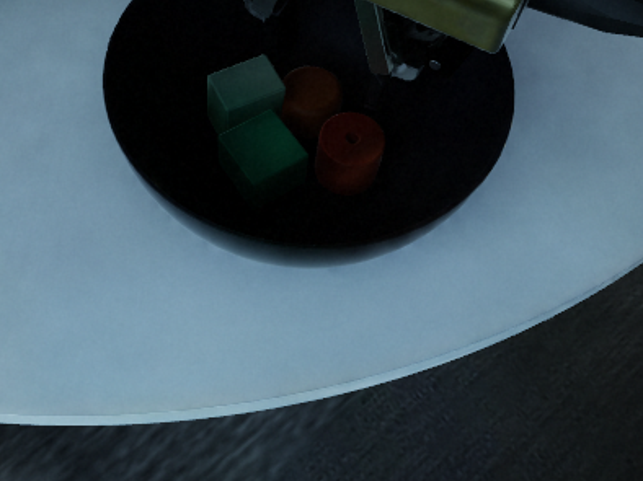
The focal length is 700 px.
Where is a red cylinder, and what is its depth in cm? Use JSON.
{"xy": [356, 160], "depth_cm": 30.9}
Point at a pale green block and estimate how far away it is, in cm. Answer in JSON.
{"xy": [232, 83], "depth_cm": 32.1}
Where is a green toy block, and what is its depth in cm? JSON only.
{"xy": [283, 162], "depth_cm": 31.3}
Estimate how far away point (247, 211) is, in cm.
32.7
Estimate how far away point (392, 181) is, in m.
0.33
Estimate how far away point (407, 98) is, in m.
0.35
